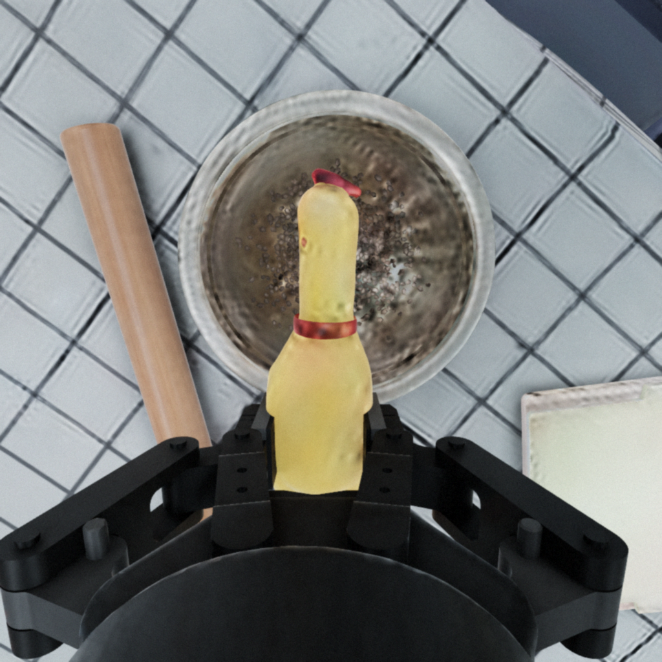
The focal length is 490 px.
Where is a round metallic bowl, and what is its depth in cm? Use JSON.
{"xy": [456, 253], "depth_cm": 22.3}
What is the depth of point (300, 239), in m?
0.172
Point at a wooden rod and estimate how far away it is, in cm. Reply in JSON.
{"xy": [143, 277], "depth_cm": 23.1}
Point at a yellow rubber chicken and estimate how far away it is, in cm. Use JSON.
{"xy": [311, 460], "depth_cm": 16.6}
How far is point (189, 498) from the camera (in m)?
0.145
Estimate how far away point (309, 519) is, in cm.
11.3
